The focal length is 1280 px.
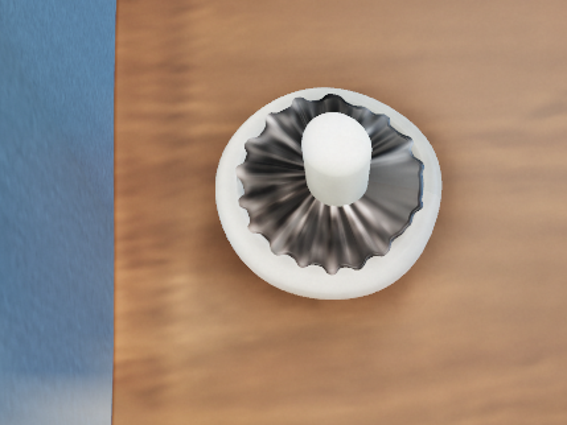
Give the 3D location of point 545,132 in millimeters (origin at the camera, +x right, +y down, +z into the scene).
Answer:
(59, -18, 287)

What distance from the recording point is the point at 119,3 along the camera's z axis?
30.3cm

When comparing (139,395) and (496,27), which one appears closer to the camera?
(139,395)

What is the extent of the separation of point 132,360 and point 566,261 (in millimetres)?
94

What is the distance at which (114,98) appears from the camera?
11.50 inches

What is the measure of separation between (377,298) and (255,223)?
3.3 centimetres

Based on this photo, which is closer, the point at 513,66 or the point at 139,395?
the point at 139,395

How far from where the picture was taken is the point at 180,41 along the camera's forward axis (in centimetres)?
29.8

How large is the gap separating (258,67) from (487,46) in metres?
0.054

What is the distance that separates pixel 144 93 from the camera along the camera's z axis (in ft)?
0.959

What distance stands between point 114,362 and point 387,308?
5.8 cm

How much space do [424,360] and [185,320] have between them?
1.99 inches

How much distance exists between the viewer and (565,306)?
269 mm

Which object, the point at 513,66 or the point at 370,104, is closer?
the point at 370,104

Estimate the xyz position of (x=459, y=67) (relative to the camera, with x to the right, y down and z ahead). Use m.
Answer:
(0.041, -0.033, 0.295)

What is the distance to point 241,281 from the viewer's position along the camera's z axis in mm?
272

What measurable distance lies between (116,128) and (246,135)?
3.8 cm

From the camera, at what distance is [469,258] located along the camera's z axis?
0.274m

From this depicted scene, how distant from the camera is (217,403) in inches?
10.24

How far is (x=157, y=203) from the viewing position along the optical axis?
0.280m

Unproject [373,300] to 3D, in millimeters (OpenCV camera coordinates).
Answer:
(19, 19, 270)
